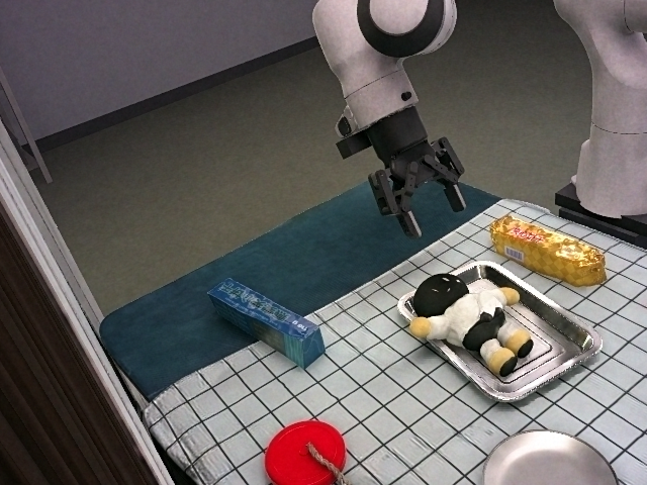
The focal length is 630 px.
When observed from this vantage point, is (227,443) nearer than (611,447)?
No

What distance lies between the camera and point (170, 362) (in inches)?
35.83

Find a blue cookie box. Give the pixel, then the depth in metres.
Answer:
[307,345], 0.833 metres

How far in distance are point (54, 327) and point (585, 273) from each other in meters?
0.73

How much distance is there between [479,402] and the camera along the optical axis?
2.457 ft

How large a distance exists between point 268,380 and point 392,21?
47.8cm

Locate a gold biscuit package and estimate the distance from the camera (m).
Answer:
(538,258), 0.916 m

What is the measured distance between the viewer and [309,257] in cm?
107.5

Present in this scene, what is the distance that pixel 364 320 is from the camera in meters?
0.91

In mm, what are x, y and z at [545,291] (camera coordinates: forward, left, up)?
(893, -320, -71)

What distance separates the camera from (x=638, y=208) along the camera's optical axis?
0.97 m

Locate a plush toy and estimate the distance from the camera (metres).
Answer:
[484,315], 0.786 metres

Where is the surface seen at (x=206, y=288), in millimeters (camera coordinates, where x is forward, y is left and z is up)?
(1049, 193, -76)

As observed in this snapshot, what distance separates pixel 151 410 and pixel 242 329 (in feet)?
0.58

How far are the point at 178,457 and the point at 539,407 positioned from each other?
1.425 feet

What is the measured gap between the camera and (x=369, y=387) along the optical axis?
801 mm

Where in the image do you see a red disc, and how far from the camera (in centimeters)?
(303, 465), 70.0 centimeters

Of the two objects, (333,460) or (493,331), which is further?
(493,331)

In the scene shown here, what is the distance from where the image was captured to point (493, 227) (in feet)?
3.21

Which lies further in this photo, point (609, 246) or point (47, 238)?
point (47, 238)

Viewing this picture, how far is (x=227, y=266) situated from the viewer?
109.4 cm
